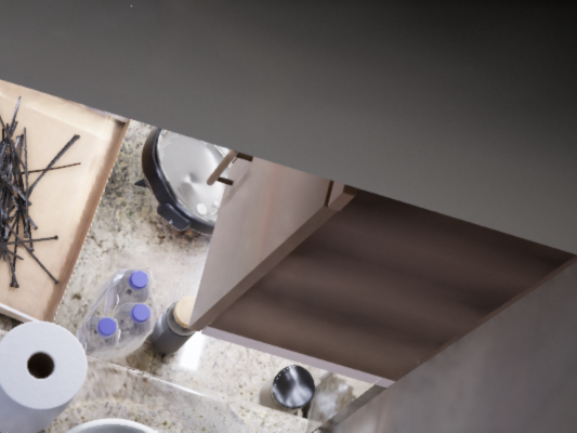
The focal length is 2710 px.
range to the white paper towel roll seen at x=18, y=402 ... 13.8ft
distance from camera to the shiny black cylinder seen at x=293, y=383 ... 15.1ft
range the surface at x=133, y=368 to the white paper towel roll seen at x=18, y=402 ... 1.3ft
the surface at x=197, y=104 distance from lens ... 9.8ft
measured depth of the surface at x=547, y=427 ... 10.5ft
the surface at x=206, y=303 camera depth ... 13.1ft
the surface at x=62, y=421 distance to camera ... 14.8ft
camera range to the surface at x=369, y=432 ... 13.7ft
